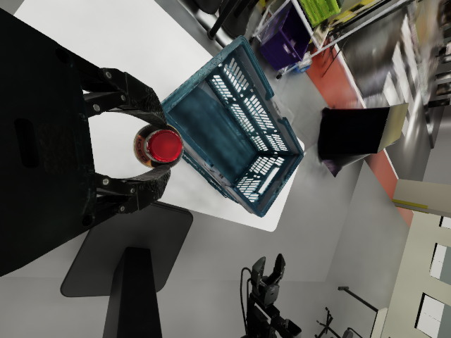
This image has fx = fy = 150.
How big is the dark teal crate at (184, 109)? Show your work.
Real span ~ 44.5 cm
Edges: (199, 68), (270, 207)
Span in pixels = sqrt((270 - 199)**2 + (207 - 68)**2) = 156 px
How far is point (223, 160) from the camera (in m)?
0.669
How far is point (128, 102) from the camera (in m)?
0.112
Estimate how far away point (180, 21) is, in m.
1.213
